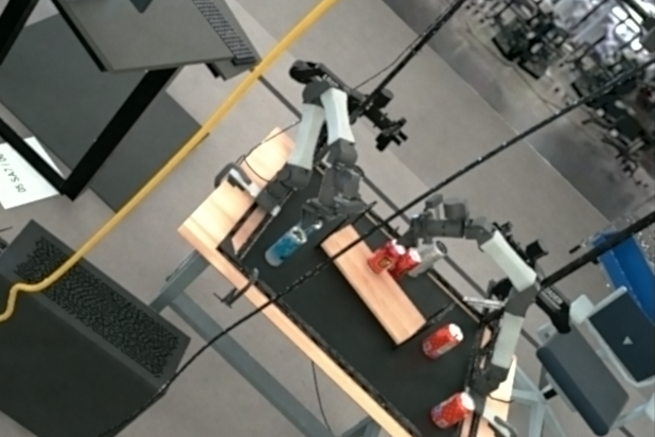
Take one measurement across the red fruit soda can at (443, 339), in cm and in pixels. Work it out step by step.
Physical size ≈ 12.8 cm
Opposite edges: (425, 352), (459, 329)
Size in pixels = √((459 − 425)² + (352 − 329)²) = 41 px
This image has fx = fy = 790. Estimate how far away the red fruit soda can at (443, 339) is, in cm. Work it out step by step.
Depth = focal length × physical size ÷ size in pixels = 790 × 12.8 ÷ 41 = 246.6 cm
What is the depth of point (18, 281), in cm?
212.3
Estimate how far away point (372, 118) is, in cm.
292.3
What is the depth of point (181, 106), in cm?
404.5
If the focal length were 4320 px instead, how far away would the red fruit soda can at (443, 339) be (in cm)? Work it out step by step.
Depth = focal length × physical size ÷ size in pixels = 4320 × 12.8 ÷ 41 = 1348.7 cm
